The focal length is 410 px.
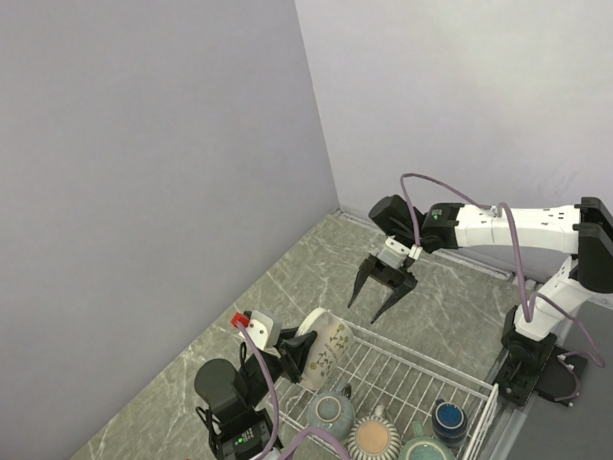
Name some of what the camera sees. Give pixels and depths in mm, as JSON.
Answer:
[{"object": "white wire dish rack", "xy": [403, 360], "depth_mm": 958}, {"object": "small dark blue cup", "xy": [453, 420], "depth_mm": 772}]

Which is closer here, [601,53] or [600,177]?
[601,53]

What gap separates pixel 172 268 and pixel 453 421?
74.0 cm

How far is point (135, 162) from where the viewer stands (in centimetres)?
91.1

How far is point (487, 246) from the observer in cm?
120.6

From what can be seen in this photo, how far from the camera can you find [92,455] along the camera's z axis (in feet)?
3.317

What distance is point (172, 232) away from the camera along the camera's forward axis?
103.9 centimetres

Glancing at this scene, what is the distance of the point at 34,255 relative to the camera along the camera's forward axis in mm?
820

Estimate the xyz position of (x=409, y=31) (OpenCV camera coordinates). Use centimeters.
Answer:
(23.4, -45.0, 92.9)

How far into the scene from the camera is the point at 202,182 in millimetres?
1058

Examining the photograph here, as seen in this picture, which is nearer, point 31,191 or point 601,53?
point 601,53

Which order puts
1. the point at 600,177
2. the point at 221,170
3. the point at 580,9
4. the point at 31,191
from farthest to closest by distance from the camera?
the point at 221,170, the point at 600,177, the point at 31,191, the point at 580,9

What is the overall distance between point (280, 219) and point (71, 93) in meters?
0.699

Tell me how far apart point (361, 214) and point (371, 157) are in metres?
0.275

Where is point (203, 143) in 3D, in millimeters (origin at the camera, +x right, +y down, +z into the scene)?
(-259, -216, 1023)

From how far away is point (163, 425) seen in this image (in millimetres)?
1028

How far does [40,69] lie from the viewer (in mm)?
728

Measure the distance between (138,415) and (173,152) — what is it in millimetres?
683
